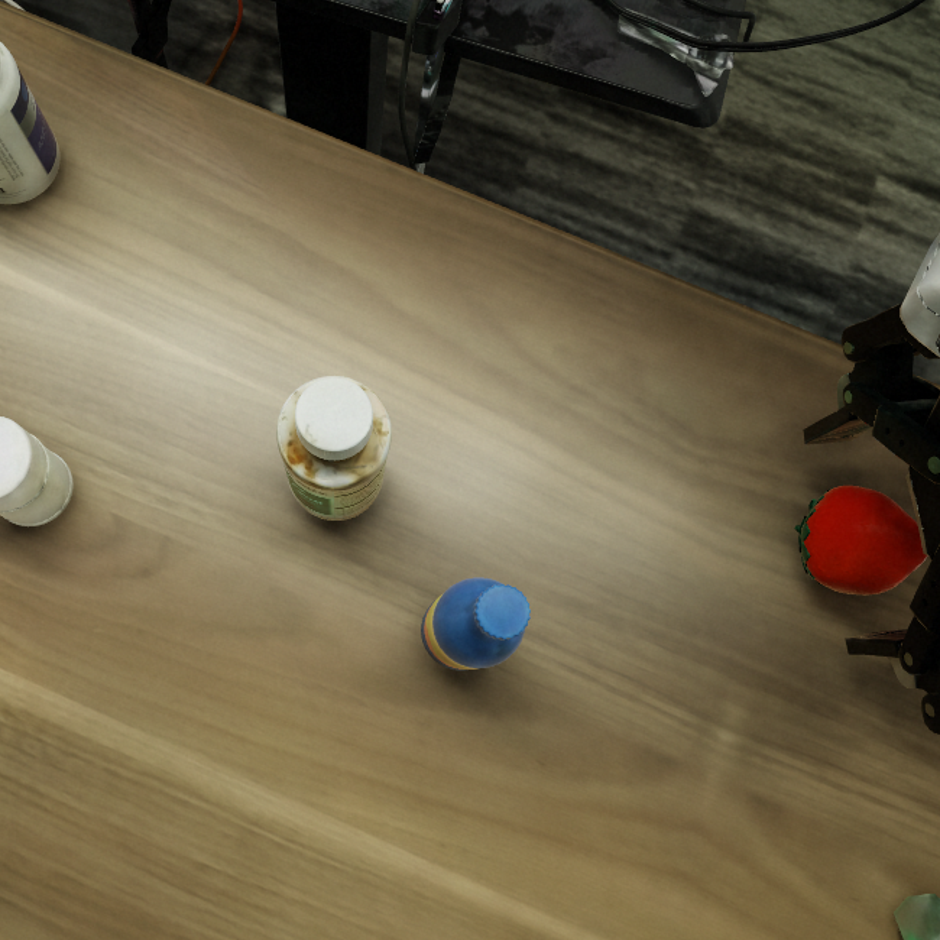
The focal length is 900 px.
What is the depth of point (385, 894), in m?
0.358
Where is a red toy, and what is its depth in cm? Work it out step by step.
Position in the image: (864, 551)
Edge pixels: (817, 581), (895, 503)
Size in the image = √((895 - 817)² + (581 - 503)²) = 110 px
Physical size ≈ 4.3 cm
Distance from the camera = focal length × physical size / size in the image = 900 × 4.3 / 110 = 35.2 cm
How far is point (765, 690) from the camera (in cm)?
38.4
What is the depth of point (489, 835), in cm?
36.5
